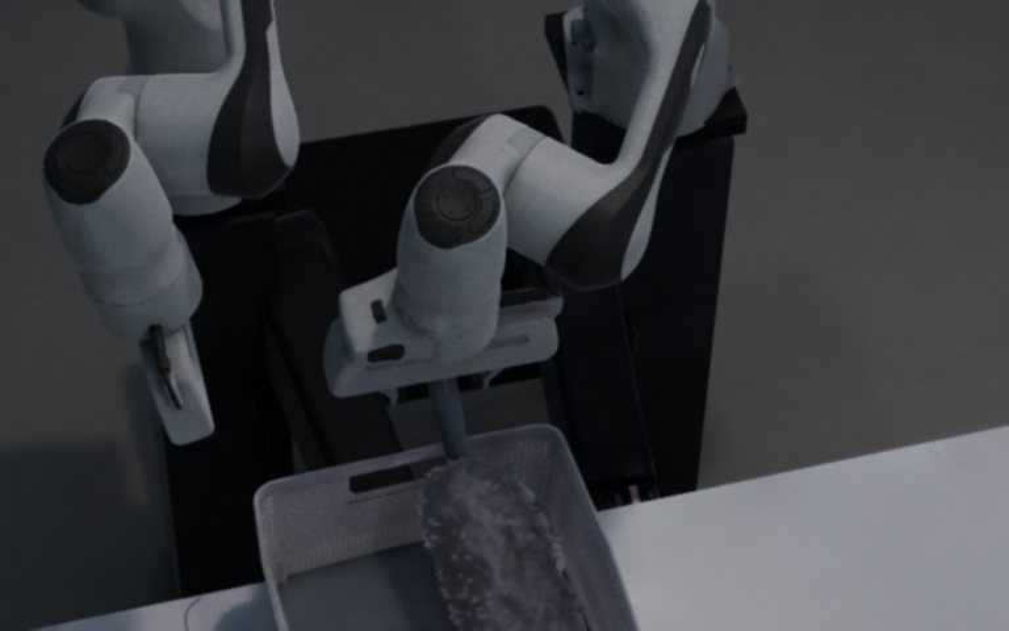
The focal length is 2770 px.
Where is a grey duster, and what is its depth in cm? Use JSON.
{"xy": [473, 547], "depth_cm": 232.1}
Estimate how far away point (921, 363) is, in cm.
367.1
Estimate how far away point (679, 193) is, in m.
2.997
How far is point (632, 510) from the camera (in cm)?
253.3
